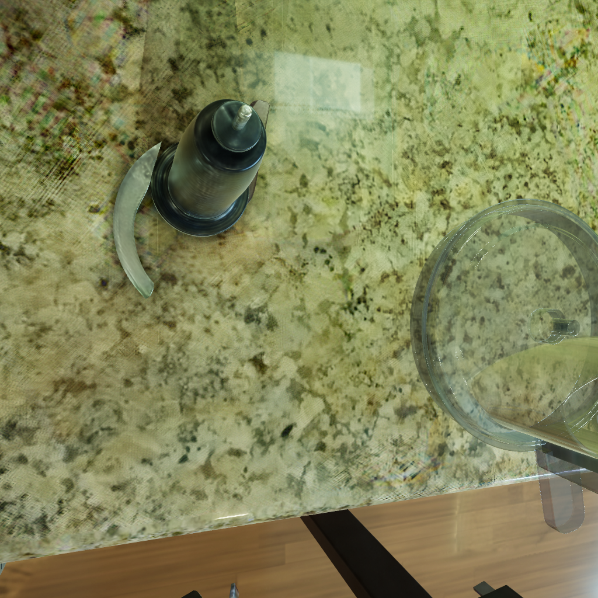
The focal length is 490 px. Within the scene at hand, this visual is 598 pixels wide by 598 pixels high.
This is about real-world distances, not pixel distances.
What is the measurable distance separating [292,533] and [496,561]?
68.7 centimetres

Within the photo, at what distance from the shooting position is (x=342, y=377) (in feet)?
1.213

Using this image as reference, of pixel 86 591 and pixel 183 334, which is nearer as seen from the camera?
pixel 183 334

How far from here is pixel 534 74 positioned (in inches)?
16.77

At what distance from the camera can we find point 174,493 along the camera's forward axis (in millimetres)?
331

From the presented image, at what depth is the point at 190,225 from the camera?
1.067 feet

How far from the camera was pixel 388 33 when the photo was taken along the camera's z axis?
0.381m

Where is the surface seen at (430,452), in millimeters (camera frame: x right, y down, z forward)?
(105, 123, 394)

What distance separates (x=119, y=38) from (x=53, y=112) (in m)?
0.066

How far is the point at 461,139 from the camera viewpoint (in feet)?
1.321

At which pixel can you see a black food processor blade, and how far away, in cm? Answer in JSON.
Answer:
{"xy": [203, 198], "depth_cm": 26.6}

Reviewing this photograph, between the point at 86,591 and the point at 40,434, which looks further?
the point at 86,591

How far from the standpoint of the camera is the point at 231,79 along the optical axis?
0.343 metres

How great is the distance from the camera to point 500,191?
1.361ft

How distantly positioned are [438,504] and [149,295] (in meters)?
1.392

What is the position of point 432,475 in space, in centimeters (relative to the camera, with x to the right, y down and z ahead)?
(10.7, 14.2, 39.4)

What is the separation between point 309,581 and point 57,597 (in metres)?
0.623

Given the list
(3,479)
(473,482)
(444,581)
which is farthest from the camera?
(444,581)
